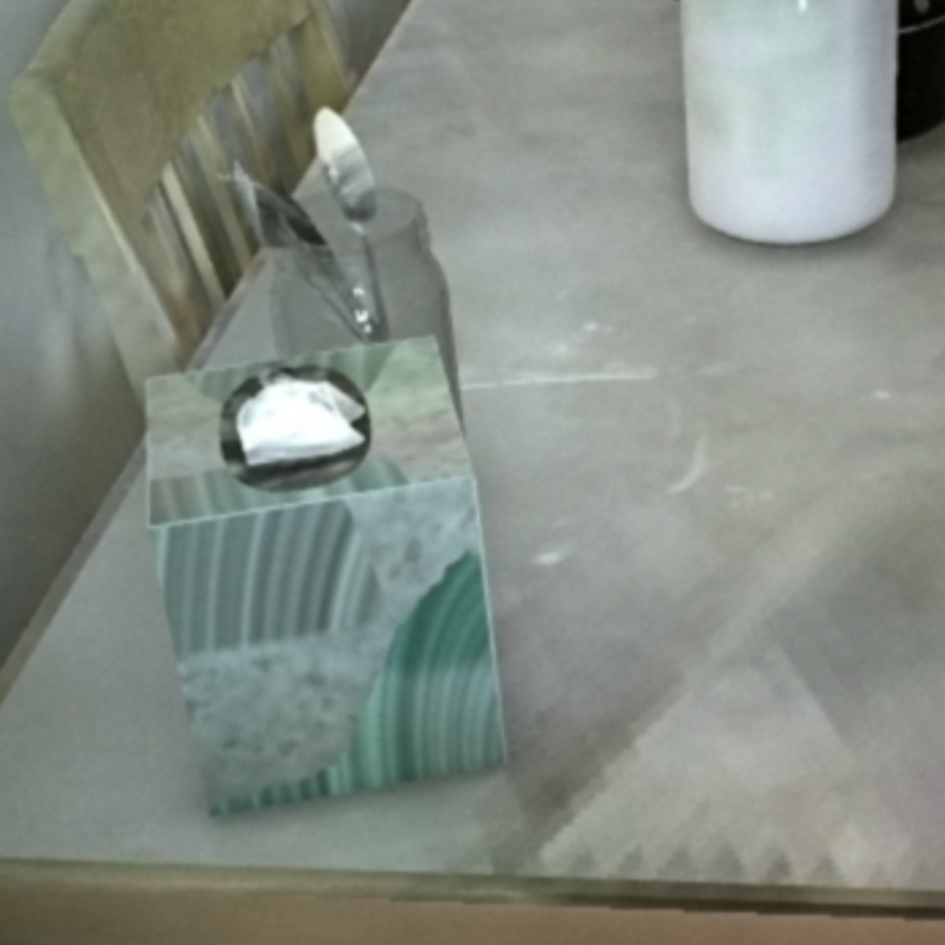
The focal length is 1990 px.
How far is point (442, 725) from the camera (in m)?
0.74
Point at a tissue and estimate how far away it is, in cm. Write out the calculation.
Pixel: (276, 412)
Edges: (295, 378), (305, 456)
Apparent size = sqrt((305 - 295)^2 + (456 - 378)^2) = 79 px
Real size ≈ 2.9 cm
Distance from the camera = focal length * real size / apparent size = 1990 * 2.9 / 79 = 73.1 cm
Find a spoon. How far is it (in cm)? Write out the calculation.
Pixel: (347, 181)
Edges: (317, 114), (373, 225)
Apparent size = sqrt((373 - 317)^2 + (225 - 114)^2) = 124 px
Real size ≈ 5.4 cm
Distance from the camera = focal length * real size / apparent size = 1990 * 5.4 / 124 = 86.7 cm
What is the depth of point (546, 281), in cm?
110.6
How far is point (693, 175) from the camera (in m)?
1.14
